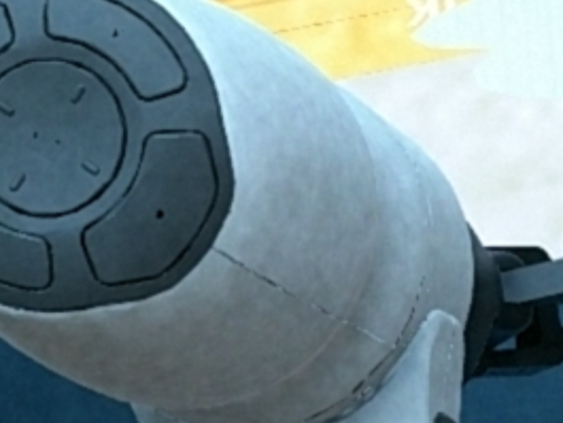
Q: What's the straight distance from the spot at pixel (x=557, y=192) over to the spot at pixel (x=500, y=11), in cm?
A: about 8.1 centimeters
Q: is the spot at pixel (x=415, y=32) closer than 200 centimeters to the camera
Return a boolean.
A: true
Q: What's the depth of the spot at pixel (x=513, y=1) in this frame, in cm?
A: about 111.1 centimeters
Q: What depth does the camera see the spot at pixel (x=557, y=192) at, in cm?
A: about 106.1 centimeters
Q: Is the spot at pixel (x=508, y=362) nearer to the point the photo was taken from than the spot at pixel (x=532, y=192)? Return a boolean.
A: true
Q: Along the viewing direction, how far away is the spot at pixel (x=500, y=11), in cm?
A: about 111.0 centimeters
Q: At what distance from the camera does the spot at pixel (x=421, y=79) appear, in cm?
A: about 110.5 centimeters
